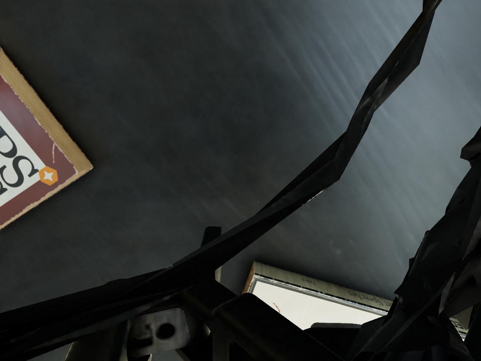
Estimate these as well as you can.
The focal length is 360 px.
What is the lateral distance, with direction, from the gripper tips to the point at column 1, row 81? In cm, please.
left 14.8 centimeters
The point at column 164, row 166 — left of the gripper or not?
yep
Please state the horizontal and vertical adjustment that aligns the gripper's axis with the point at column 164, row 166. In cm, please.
left 7.8 centimeters, then up 2.3 centimeters
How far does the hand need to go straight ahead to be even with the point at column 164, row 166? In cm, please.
3.7 centimeters
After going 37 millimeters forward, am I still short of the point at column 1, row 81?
nope
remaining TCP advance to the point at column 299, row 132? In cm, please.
3.5 centimeters
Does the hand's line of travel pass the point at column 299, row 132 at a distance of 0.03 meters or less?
nope
